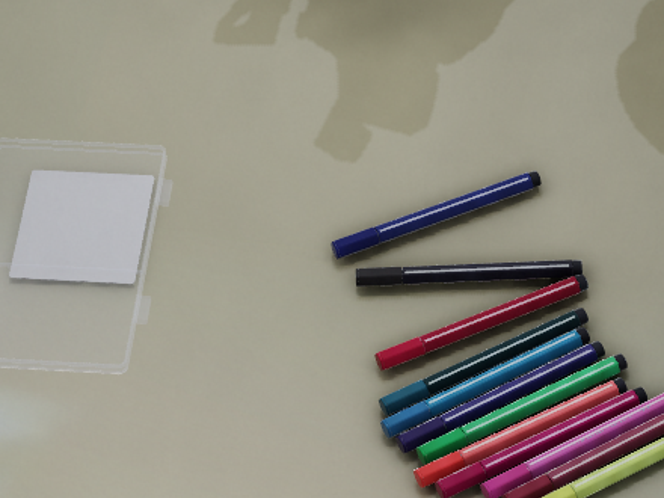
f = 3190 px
Q1. Estimate depth: the orange marker cap near (439, 473). Answer in feet. Round it. Tell me briefly.
A1. Close to 6 feet.

Q2. In this image, is the black marker near (516, 267) over 9 feet away from the camera?
A2. no

Q3. Compute the depth of the blue marker cap near (349, 248) in camera coordinates. Answer in feet. Round it. Tell me briefly.
A3. 6 feet, roughly.

Q4. Range to the purple marker near (557, 367) in feet? Round it. Tell me briefly.
A4. I'd say 6 feet.

Q5. What's the z-distance of the dark green marker near (498, 353) from the camera in feet? Round it. Tell me briefly.
A5. The dark green marker near (498, 353) sits about 6 feet away.

Q6. Tell me the distance between the camera and the dark red marker near (611, 450). Answer in feet. Round it. Tell me briefly.
A6. 6 feet or so.

Q7. Camera distance of the point at (332, 448) in feet? Round it. Tell me briefly.
A7. Approximately 6 feet.

